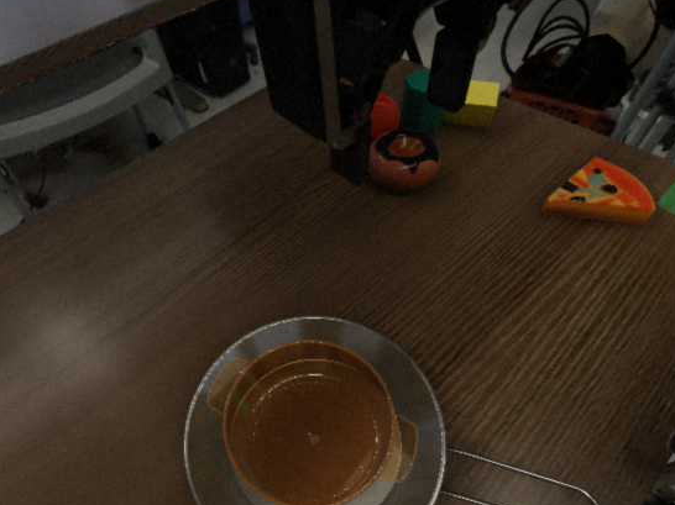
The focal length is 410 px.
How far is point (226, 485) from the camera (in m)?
0.219
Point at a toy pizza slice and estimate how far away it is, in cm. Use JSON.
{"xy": [610, 200], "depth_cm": 30.0}
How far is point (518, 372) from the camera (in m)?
0.250
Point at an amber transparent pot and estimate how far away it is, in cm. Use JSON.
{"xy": [318, 408], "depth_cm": 24.0}
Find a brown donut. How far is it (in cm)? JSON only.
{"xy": [397, 151], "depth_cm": 34.4}
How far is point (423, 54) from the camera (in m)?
1.838
